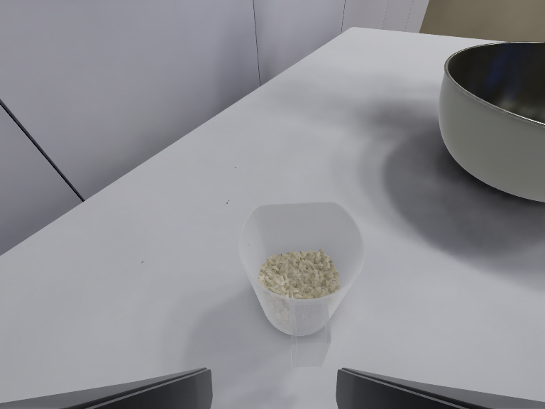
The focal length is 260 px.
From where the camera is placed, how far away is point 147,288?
8.23 inches

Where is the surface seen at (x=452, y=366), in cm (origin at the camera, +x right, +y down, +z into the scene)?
(11.4, 10.2, 16.3)

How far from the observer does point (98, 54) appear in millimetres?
296

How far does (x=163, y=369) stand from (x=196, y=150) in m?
0.249

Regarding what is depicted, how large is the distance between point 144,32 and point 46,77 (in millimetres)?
127

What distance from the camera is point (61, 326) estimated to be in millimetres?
192

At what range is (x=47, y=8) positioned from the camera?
9.78 inches

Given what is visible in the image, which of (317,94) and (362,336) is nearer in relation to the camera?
(362,336)

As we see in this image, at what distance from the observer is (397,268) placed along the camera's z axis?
211mm

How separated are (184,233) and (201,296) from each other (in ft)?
0.226

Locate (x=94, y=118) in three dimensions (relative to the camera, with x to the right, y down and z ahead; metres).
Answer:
(-0.221, -0.107, 0.319)

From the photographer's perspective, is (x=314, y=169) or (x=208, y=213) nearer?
(x=208, y=213)

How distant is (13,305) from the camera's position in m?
0.205

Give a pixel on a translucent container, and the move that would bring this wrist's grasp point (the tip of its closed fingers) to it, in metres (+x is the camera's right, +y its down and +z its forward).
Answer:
[291,253], offset (0.014, -0.019, 0.113)

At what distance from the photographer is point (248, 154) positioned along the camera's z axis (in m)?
0.328

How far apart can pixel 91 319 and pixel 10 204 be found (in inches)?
7.84

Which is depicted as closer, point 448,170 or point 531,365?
point 531,365

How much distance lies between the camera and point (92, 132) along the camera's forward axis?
0.324 metres
